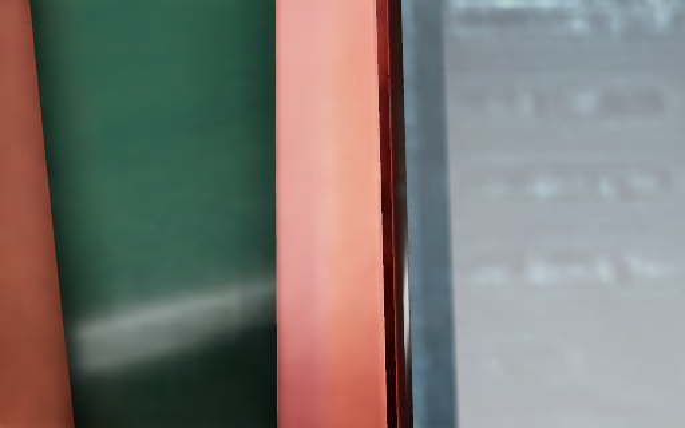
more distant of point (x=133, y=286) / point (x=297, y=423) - point (x=133, y=286)
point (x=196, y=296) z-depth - 11 centimeters
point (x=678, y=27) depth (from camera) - 9 centimeters
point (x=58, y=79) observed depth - 12 centimeters
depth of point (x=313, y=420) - 7 centimeters
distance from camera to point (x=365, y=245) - 8 centimeters
